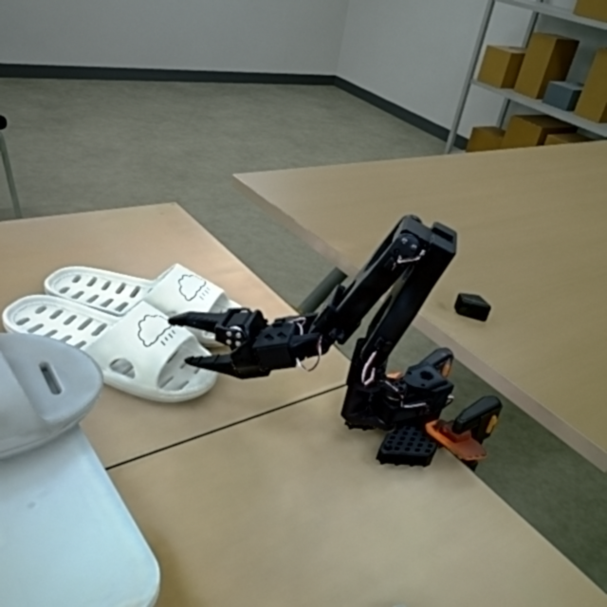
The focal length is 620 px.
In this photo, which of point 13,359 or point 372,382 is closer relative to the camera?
point 13,359

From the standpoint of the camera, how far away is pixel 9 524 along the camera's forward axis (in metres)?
0.333

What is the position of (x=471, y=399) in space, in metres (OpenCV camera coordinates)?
(0.529, 0.303, 1.950)

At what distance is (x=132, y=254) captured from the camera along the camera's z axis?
92.9 cm

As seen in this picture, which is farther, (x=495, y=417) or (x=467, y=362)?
(x=467, y=362)

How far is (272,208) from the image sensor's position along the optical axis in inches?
46.37

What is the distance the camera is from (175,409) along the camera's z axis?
2.180 feet

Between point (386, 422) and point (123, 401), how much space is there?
0.916 ft

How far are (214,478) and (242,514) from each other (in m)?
0.048

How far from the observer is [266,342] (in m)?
0.608

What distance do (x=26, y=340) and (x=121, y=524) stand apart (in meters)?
0.160

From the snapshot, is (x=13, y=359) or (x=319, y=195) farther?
(x=319, y=195)

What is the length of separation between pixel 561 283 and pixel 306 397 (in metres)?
0.599

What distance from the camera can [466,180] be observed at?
148.5 cm

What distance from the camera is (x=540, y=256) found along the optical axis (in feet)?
3.841

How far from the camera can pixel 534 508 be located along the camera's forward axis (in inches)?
63.08

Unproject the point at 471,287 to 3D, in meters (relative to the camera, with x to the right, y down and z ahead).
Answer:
(0.276, -0.026, 1.016)
